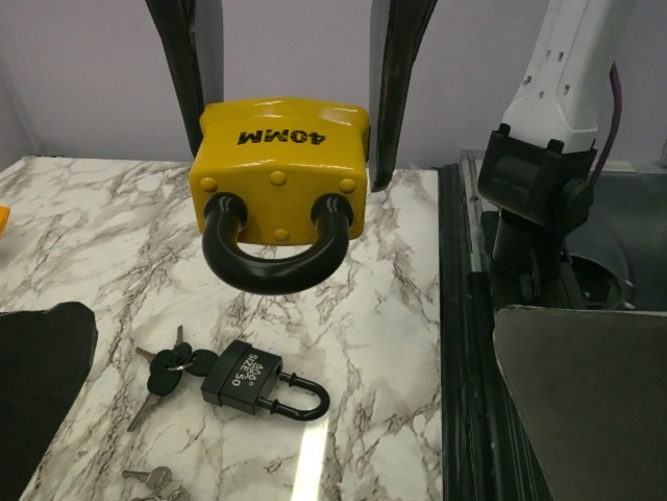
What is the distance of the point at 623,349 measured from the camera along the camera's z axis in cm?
7.1

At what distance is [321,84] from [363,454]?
543 mm

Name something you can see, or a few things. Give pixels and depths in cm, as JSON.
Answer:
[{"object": "yellow padlock", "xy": [238, 175], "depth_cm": 11.2}, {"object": "black padlock", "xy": [246, 373], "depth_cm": 38.9}, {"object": "silver keys", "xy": [165, 493], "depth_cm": 33.5}, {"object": "black headed keys", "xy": [171, 366], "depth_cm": 40.6}]

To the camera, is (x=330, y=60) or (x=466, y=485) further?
(x=330, y=60)

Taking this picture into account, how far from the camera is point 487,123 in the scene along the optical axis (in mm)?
720

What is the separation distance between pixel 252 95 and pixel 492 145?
0.454 metres

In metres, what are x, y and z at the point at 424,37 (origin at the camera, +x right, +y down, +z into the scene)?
(0.127, -0.298, 0.657)

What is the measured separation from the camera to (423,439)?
1.189 ft

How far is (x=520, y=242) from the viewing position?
1.449ft

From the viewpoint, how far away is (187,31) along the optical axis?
0.402ft

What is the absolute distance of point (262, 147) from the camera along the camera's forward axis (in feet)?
0.381

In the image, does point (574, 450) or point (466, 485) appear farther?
point (466, 485)

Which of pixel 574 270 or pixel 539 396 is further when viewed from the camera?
pixel 574 270

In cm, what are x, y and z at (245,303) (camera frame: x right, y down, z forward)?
(-9.3, 5.5, 49.5)

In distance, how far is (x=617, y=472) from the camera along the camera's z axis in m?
0.073

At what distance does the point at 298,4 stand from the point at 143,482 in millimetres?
604

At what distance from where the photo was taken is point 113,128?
816mm

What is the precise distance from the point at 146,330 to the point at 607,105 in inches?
26.83
